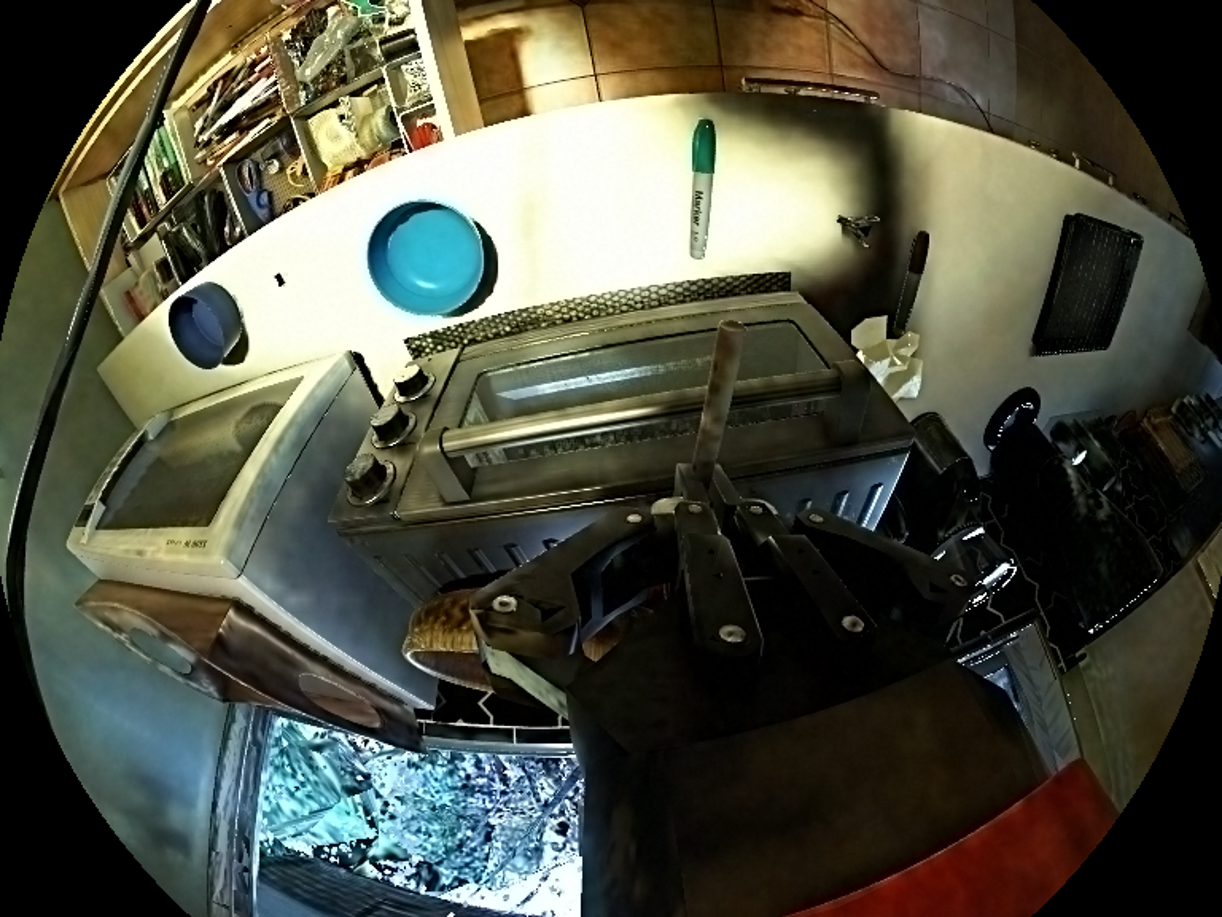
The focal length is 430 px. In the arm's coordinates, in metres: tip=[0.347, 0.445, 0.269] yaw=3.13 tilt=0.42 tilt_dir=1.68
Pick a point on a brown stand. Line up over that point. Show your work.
Brown stand: at (285, 674)
Where the gripper would land: (631, 249)
Offset right in the picture: about -0.323 m
Offset up in the picture: about -0.211 m
Picture right, in the arm's axes = (cos(yaw), sin(yaw)) = (cos(3.13), sin(3.13)) = (-1.000, 0.012)
Picture up, in the arm's axes = (-sin(yaw), cos(yaw)) = (-0.012, -1.000)
Move = offset right * picture right + offset up * picture up = -0.323 * (-1.000, 0.012) + (-0.211) * (-0.012, -1.000) = (0.326, 0.207) m
New position = tip + move = (0.347, 0.445) + (0.326, 0.207) = (0.673, 0.652) m
Length of the move = sqrt(0.326^2 + 0.207^2) = 0.386 m
Lined up before the move (within 0.02 m)? 0.386 >= 0.02, so no
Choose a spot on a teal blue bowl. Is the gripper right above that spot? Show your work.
Teal blue bowl: at (431, 257)
Where the gripper would land: (631, 249)
Offset right in the picture: about -0.197 m
Offset up in the picture: about 0.004 m
Picture right, in the arm's axes = (cos(yaw), sin(yaw)) = (cos(3.13), sin(3.13)) = (-1.000, 0.012)
Picture up, in the arm's axes = (-sin(yaw), cos(yaw)) = (-0.012, -1.000)
Move = offset right * picture right + offset up * picture up = -0.197 * (-1.000, 0.012) + 0.004 * (-0.012, -1.000) = (0.197, -0.006) m
New position = tip + move = (0.347, 0.445) + (0.197, -0.006) = (0.544, 0.439) m
Length of the move = sqrt(0.197^2 + (-0.006)^2) = 0.197 m
Lined up (within 0.02 m)? 0.197 >= 0.02, so no
